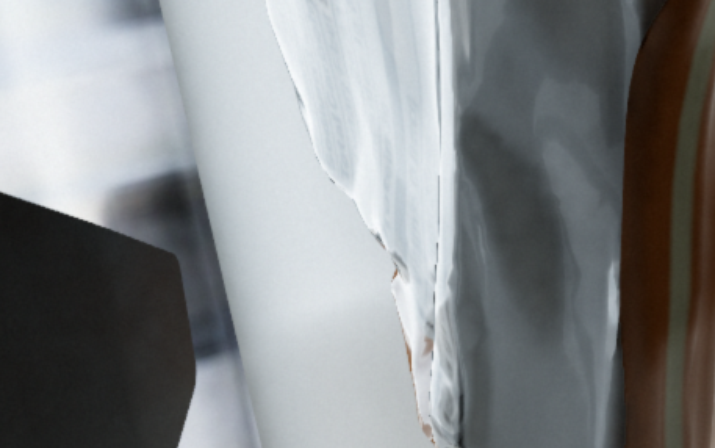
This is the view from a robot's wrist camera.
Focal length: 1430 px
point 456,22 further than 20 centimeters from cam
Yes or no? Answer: No.
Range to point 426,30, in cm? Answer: 10.8 centimeters.
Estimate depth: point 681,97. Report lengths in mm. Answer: 76 millimeters.
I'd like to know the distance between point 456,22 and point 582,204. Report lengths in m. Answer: 0.014 meters.
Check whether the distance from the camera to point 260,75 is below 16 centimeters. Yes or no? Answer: No.
